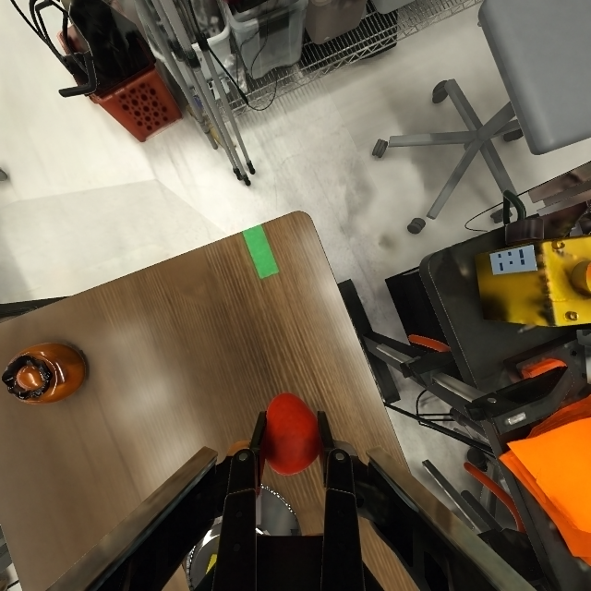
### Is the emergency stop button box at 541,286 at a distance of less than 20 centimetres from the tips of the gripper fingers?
no

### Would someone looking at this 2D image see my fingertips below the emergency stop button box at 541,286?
yes

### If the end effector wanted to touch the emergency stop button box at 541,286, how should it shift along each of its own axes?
21.4 centimetres right; 10.4 centimetres up; 1.8 centimetres forward

